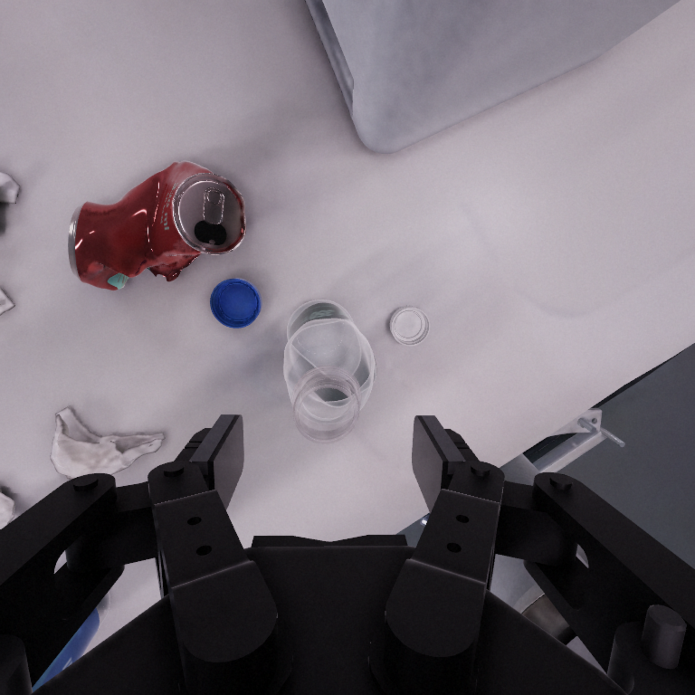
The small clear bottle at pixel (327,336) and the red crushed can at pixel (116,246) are 17.9 centimetres apart.
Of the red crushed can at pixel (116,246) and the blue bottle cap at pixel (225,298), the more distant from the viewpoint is the blue bottle cap.
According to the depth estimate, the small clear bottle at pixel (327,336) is 21.6 centimetres from the camera.
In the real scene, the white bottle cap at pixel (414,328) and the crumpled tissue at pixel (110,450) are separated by 28.2 centimetres, point to point.
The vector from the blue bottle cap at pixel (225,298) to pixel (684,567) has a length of 32.1 centimetres.
